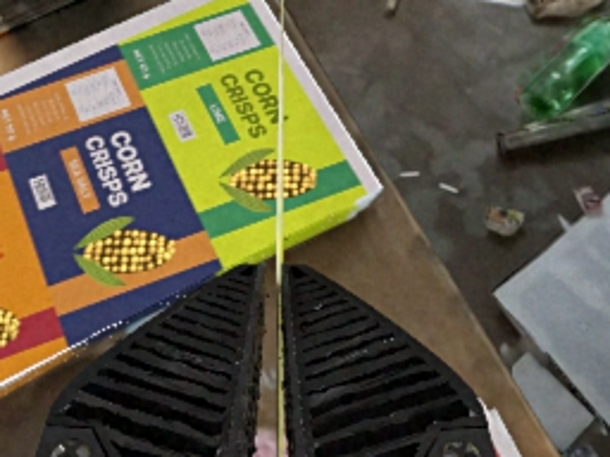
<question>whats closer to the camera the spot at pixel (x=592, y=84) or the spot at pixel (x=606, y=391)
A. the spot at pixel (x=606, y=391) B. the spot at pixel (x=592, y=84)</question>
<answer>A</answer>
<question>Check the photo: how much farther is the spot at pixel (x=594, y=432) than the spot at pixel (x=401, y=213)?
A. 119.9 cm B. 237.8 cm C. 60.5 cm</question>
<answer>C</answer>
<question>Which is nearest the camera out of the spot at pixel (x=177, y=446) and the spot at pixel (x=315, y=189)?
A. the spot at pixel (x=177, y=446) B. the spot at pixel (x=315, y=189)</question>
<answer>A</answer>
<question>Could you estimate how far the spot at pixel (x=442, y=277) is from the camera?
A. 67.0 cm B. 41.5 cm</question>
<answer>A</answer>
